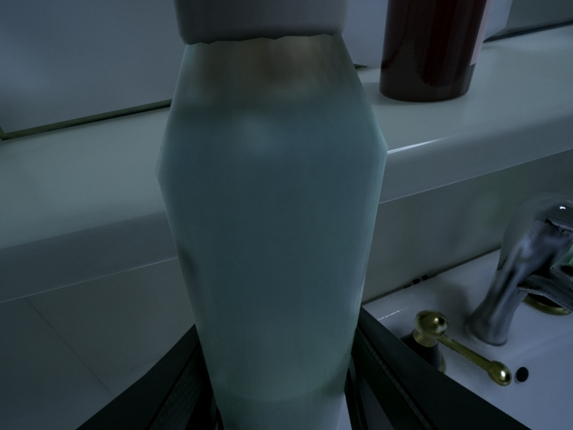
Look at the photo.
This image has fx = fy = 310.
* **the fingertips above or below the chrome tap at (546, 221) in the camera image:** below
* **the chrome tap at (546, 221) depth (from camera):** 0.279 meters
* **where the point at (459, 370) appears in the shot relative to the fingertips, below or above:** below
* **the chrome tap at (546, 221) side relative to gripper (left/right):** right
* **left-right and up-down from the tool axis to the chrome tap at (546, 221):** right by 0.250 meters, down by 0.055 meters
